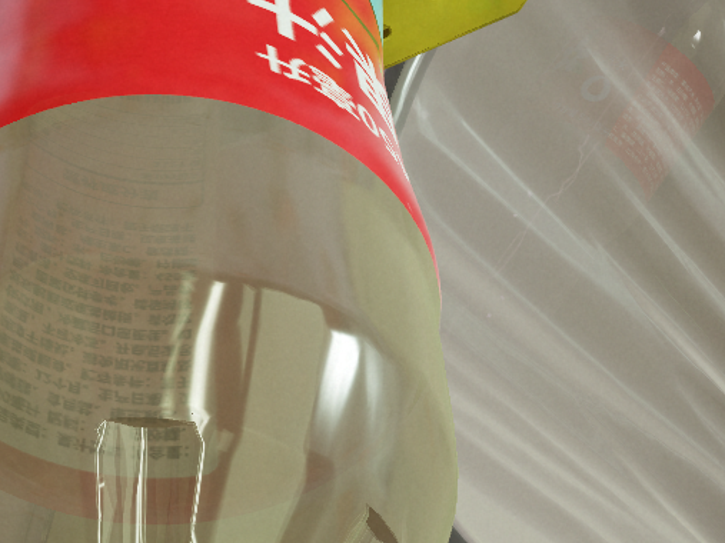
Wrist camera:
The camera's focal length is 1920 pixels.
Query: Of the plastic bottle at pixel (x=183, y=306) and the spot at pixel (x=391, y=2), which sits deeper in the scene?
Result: the spot at pixel (x=391, y=2)
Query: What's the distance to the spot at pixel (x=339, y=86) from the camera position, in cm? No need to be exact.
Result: 21 cm
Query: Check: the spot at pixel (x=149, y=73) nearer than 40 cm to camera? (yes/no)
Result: yes
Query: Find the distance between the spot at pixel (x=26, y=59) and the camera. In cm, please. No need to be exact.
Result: 20 cm
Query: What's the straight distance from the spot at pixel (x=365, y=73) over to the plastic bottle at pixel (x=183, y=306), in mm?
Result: 60 mm
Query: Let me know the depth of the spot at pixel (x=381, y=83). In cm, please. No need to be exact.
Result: 23 cm
